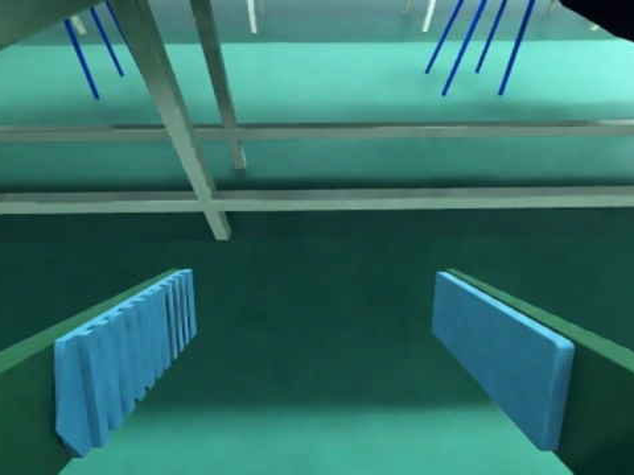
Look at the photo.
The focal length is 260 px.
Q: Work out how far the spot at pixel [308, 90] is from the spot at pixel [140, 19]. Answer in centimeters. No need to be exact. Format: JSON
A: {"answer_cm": 117}
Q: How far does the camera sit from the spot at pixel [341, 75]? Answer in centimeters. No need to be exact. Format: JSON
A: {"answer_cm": 155}
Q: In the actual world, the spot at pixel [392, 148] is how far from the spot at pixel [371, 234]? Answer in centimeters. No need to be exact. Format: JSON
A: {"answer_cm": 48}
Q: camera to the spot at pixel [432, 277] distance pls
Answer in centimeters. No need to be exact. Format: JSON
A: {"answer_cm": 71}
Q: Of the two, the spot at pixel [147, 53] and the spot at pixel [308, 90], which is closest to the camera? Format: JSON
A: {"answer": "spot at pixel [147, 53]"}
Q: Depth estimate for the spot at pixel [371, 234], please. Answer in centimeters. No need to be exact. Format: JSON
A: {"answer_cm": 80}
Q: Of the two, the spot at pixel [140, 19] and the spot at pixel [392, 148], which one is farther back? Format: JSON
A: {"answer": "spot at pixel [392, 148]"}
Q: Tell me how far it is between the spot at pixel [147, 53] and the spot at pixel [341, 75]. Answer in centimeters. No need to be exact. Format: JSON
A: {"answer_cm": 138}
